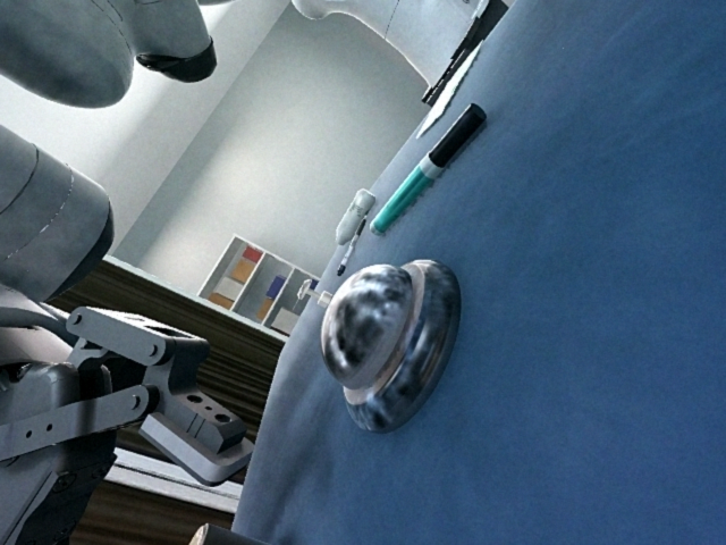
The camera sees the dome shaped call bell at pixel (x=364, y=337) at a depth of 9 centimetres.
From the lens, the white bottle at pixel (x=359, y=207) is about 47 centimetres away.
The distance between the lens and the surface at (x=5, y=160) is 15 centimetres.
